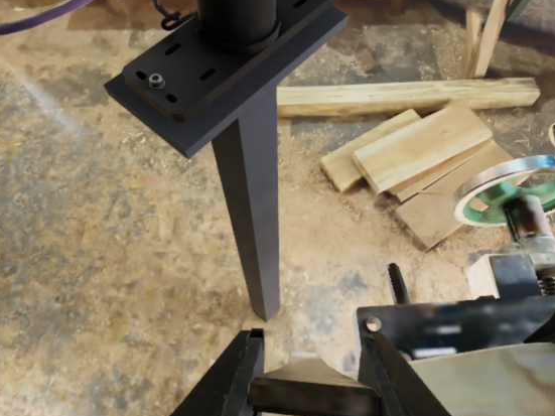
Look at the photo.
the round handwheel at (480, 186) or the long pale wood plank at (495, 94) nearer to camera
the round handwheel
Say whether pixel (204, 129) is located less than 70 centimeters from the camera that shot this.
yes
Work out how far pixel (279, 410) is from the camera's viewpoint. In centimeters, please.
6.7 centimeters
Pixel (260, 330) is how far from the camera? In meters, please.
0.092 meters
